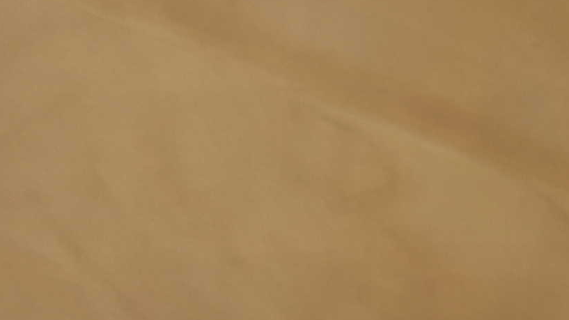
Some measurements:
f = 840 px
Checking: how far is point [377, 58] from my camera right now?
about 18.1 cm
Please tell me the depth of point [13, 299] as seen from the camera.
about 18.1 cm
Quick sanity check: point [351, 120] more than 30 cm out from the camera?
no
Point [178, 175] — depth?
about 18.1 cm
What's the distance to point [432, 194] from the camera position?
about 18.0 cm
